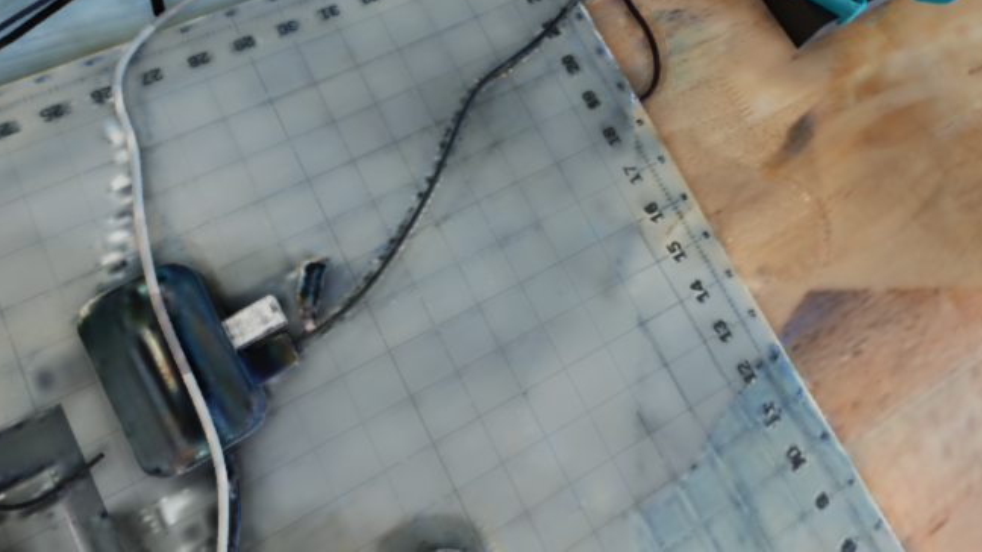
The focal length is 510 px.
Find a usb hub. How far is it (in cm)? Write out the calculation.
Pixel: (135, 370)
Edge pixels: (106, 291), (177, 475)
Span in pixels = sqrt((177 - 106)**2 + (475 - 291)**2) = 197 px
Actual span ~ 9.0 cm
Distance = focal length * actual span / span in pixels = 510 * 9.0 / 197 = 23.3 cm
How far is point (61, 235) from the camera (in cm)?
25.4
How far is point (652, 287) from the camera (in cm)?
28.6
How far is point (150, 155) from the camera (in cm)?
26.8
